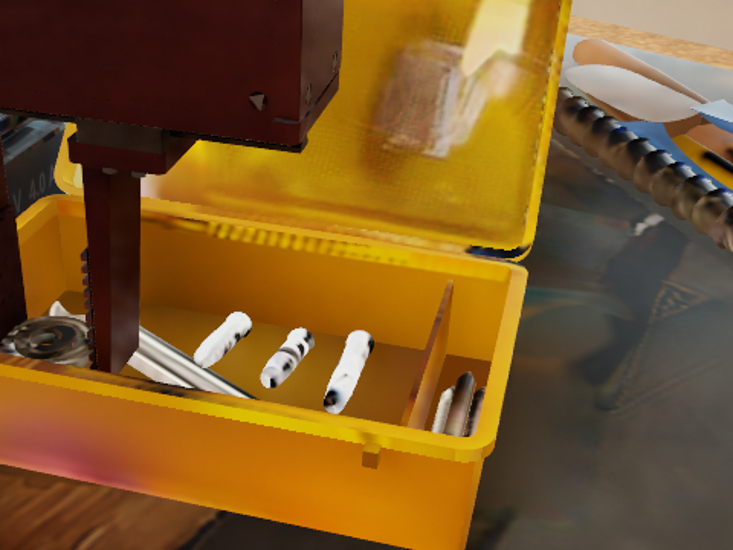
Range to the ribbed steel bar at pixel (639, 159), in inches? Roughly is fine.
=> 20
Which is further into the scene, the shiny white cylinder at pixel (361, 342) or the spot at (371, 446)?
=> shiny white cylinder at pixel (361, 342)
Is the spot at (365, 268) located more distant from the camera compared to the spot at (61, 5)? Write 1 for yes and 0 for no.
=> 1
